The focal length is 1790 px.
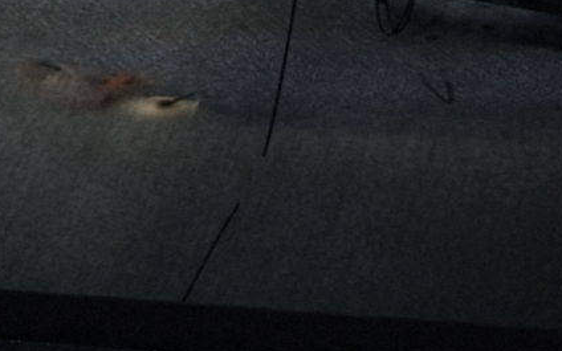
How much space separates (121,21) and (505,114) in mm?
824

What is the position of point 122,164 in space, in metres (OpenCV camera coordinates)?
(-0.280, -0.019, 3.157)

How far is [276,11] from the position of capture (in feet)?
11.640

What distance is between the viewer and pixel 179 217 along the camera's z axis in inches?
118.95

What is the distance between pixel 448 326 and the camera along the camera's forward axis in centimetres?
261.1

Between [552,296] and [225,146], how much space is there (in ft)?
2.264

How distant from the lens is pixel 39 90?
11.057 ft

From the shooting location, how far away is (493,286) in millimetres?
2823

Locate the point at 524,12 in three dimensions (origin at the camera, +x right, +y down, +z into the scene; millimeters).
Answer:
(473, -317, 3481)

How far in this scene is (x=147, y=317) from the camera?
271.0 cm

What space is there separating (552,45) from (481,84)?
0.185m

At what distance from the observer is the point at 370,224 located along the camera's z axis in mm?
2972

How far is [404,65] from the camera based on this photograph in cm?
335.7

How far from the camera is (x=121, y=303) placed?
2.704 meters

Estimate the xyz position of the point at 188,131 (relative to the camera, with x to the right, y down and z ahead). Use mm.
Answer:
(-166, -79, 3227)
